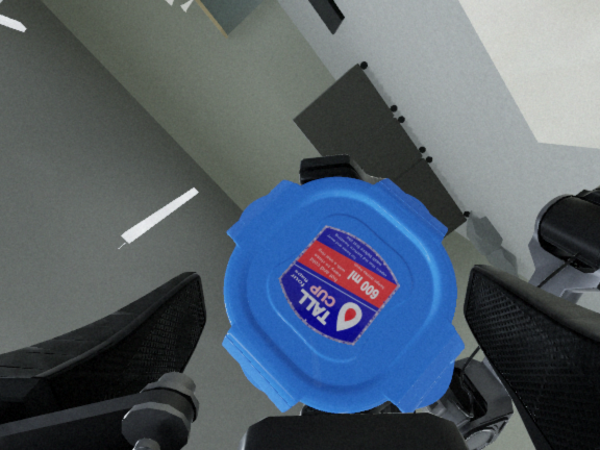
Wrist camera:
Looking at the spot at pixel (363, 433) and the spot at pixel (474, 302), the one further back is the spot at pixel (474, 302).
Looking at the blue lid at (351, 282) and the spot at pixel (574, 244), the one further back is the spot at pixel (574, 244).
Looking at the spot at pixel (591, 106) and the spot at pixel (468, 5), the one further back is the spot at pixel (468, 5).
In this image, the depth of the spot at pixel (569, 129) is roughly 54 centimetres.
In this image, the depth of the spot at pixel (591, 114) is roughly 48 centimetres.
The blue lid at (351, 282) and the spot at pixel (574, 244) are 36 centimetres apart.
